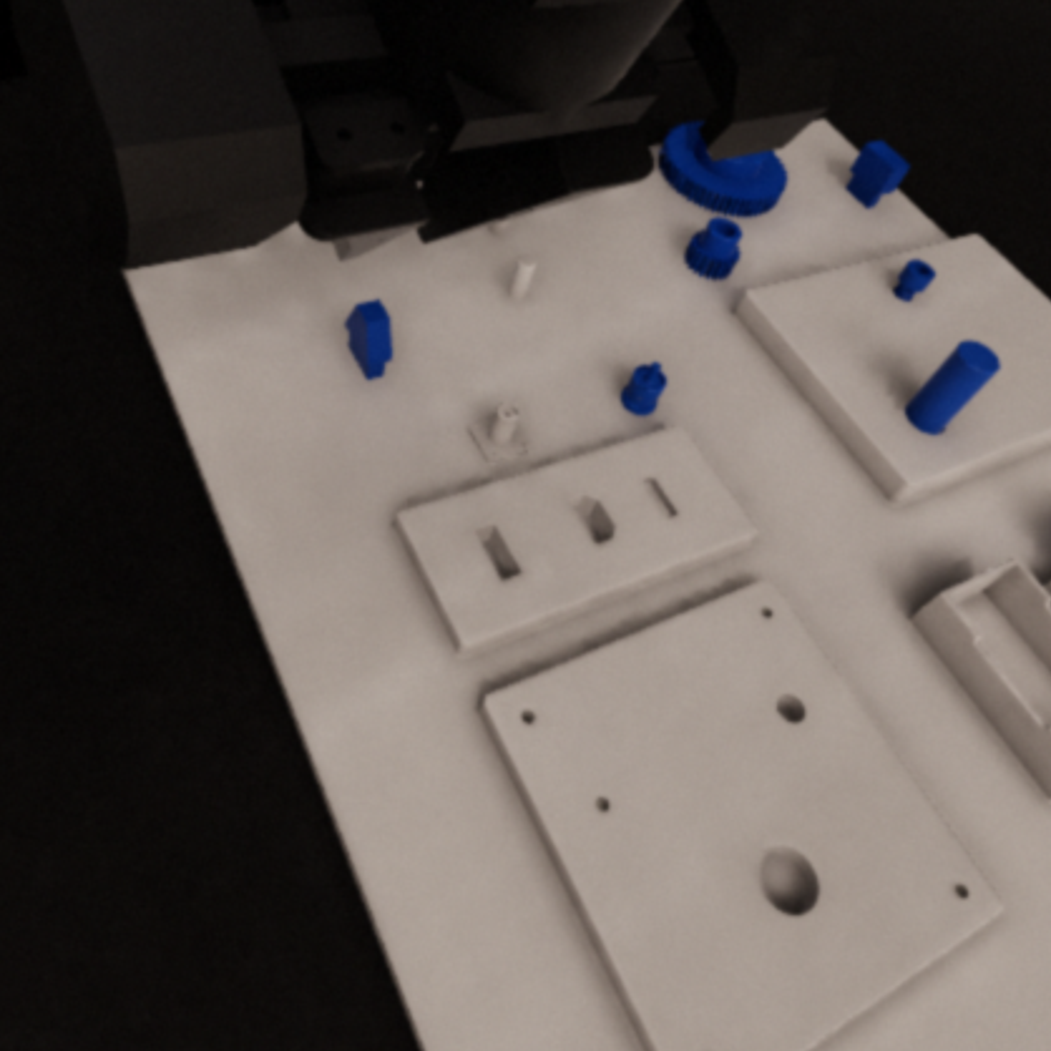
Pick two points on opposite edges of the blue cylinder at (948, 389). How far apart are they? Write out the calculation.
Real span: about 3.9 cm
Edge pixels: (914, 427), (987, 347)
Apparent span = sqrt((987 - 914)^2 + (427 - 347)^2) = 108 px
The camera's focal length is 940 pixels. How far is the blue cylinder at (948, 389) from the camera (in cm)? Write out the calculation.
Distance from the camera = focal length * real span / apparent span = 940 * 3.9 / 108 = 33.9 cm
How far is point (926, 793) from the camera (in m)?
0.285
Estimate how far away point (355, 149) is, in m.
0.191
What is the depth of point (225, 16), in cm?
17.5
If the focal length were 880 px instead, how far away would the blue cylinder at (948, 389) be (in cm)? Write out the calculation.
Distance from the camera = focal length * real span / apparent span = 880 * 3.9 / 108 = 31.8 cm
